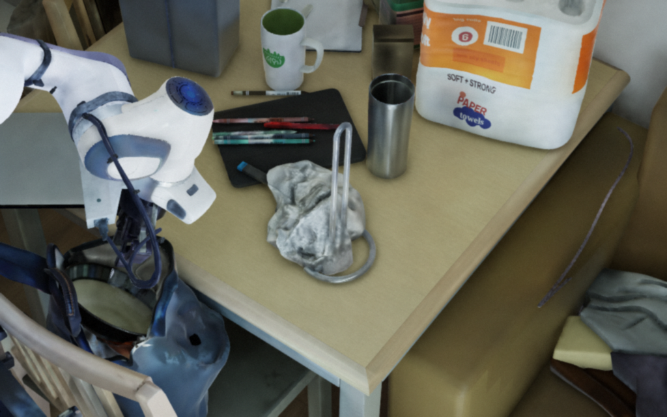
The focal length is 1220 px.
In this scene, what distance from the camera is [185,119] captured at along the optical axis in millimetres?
1570

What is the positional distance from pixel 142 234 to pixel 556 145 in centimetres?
86.1

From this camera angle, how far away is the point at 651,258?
2347mm

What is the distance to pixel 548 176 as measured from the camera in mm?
2227

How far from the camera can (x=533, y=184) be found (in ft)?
7.219

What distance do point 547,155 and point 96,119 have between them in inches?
38.64

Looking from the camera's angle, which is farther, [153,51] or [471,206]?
[153,51]

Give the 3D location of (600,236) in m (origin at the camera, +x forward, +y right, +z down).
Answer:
(2.237, 0.488, 0.051)

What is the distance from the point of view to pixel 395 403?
2.158m

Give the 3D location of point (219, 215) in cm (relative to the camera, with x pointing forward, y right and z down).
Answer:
(213.8, -20.0, 1.2)

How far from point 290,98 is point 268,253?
1.218ft

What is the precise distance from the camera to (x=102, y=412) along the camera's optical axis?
1.999m

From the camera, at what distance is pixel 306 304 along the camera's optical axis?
2.013 meters

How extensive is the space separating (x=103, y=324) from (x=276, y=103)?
1.999ft

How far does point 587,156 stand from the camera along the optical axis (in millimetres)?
2351

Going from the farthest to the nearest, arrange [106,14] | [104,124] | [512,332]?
1. [106,14]
2. [512,332]
3. [104,124]

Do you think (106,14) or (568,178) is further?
(106,14)
